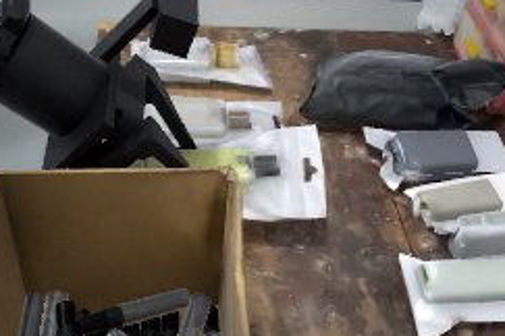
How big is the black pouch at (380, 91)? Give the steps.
Real size ≈ 17.0 cm
Edge pixels: (311, 91), (502, 91)
Size in the image = 502 - 311 = 191 px
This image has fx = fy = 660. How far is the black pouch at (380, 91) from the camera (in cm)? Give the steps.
Depth = focal length * real size / size in the image = 660 * 17.0 / 191 = 58.7 cm
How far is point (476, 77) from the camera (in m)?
0.586
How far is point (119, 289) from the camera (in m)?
0.426
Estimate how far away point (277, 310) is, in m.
0.461
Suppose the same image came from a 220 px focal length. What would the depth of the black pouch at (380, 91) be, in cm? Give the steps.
Depth = focal length * real size / size in the image = 220 * 17.0 / 191 = 19.6 cm
